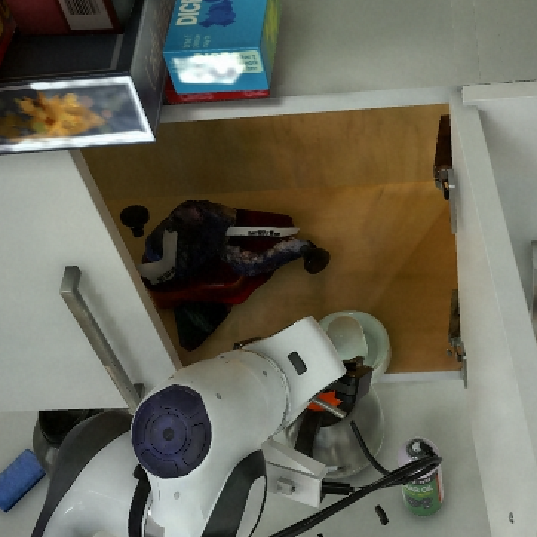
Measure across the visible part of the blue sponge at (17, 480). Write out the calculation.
Real size ≈ 5.7 cm
Opposite edges: (5, 468), (28, 491)
Apparent size = √((28 - 5)² + (491 - 468)²) = 33 px
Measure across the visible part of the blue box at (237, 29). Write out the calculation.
Real size ≈ 9.4 cm
Opposite edges: (167, 33), (278, 28)
Apparent size = √((278 - 167)² + (33 - 28)²) = 111 px
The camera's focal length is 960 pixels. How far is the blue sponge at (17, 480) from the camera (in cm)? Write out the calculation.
Distance from the camera = focal length · real size / apparent size = 960 · 5.7 / 33 = 165.8 cm
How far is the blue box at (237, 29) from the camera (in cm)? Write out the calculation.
Distance from the camera = focal length · real size / apparent size = 960 · 9.4 / 111 = 81.3 cm
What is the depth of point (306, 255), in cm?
120.0
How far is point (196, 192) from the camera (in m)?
1.33
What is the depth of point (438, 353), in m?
1.13
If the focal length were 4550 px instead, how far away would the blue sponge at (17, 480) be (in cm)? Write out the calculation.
Distance from the camera = focal length · real size / apparent size = 4550 · 5.7 / 33 = 785.9 cm
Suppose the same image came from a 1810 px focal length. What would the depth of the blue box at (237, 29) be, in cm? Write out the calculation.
Distance from the camera = focal length · real size / apparent size = 1810 · 9.4 / 111 = 153.3 cm
